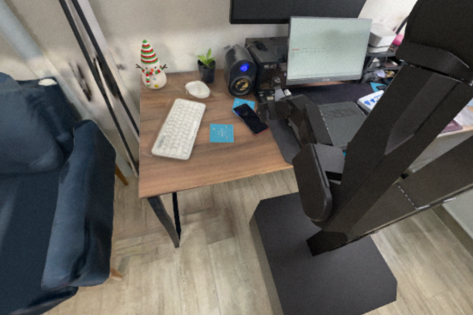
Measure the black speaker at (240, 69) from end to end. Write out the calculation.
True size ~ 20.8 cm
Endpoints: (240, 46), (240, 96)
Size in the image = 96 - 46 = 50 px
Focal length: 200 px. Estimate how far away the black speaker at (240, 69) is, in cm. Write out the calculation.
Depth = focal length * true size / size in the image = 200 * 20.8 / 50 = 83.2 cm
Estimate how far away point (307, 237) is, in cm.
108.9
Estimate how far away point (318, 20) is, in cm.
80.2
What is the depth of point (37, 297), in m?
0.67
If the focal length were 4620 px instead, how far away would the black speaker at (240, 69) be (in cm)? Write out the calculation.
Depth = focal length * true size / size in the image = 4620 * 20.8 / 50 = 1921.9 cm
